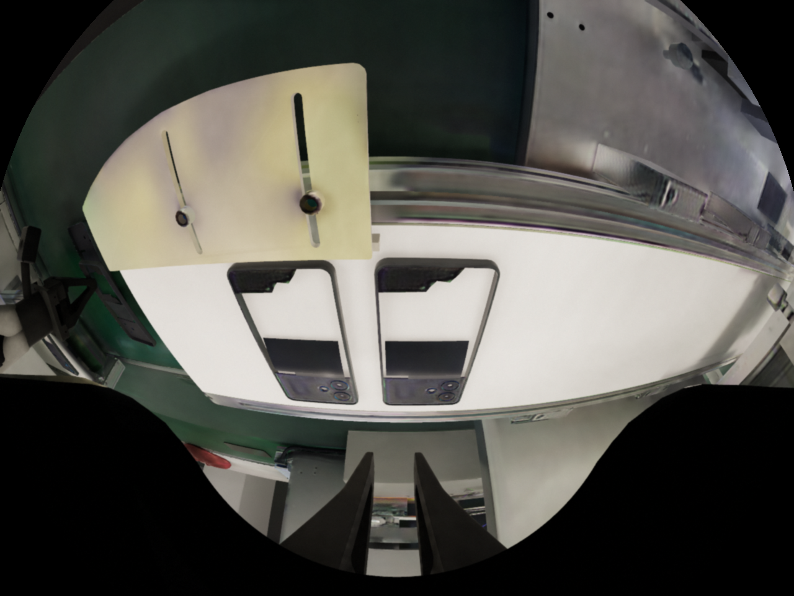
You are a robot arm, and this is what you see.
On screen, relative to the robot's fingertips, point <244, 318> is higher.
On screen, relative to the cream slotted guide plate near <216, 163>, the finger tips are lower.
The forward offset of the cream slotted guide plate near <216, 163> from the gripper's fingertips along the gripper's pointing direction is 3.4 cm.
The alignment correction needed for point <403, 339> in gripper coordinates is 0.6 cm to the right and 1.6 cm up.
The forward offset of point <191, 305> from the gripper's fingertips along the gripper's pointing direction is 9.3 cm.
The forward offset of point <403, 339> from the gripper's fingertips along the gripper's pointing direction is 10.4 cm.
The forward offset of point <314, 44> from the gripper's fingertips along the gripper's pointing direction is 11.3 cm.
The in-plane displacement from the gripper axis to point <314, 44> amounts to 6.3 cm to the left and 25.5 cm up.
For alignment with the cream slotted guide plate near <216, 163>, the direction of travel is left.
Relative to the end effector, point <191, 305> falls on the left.
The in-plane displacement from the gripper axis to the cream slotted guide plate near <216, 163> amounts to 8.9 cm to the left and 14.1 cm up.
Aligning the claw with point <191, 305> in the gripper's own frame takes 17.2 cm to the left and 4.5 cm up.
